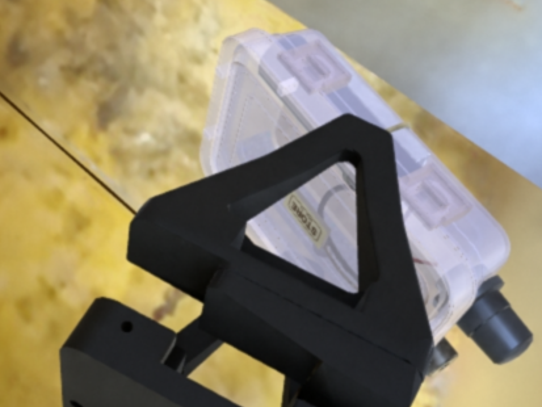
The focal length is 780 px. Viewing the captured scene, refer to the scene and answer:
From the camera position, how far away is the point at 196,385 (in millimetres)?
148

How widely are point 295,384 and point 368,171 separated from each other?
8.2 cm

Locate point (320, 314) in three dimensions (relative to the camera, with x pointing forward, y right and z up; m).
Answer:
(0.154, 0.010, -0.022)

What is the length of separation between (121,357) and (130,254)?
3.1 cm

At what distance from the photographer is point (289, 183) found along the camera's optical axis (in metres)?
0.192

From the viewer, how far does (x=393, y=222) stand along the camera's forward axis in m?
0.188

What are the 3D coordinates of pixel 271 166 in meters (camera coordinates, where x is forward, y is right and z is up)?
(0.190, 0.000, 0.009)

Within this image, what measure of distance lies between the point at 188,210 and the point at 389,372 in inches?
2.05

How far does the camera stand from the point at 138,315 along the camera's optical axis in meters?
0.154

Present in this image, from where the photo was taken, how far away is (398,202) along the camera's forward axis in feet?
0.639

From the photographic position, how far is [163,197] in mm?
165

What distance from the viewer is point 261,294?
15.5 cm

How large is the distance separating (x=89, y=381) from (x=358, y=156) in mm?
91

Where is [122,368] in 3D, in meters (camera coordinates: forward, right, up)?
(0.147, -0.028, -0.032)

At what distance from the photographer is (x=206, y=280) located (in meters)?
0.166

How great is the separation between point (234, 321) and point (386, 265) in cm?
3.7

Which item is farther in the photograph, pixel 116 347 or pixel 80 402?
pixel 80 402

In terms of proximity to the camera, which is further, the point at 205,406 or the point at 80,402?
the point at 80,402

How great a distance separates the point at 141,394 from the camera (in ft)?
0.490

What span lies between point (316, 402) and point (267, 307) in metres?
0.026
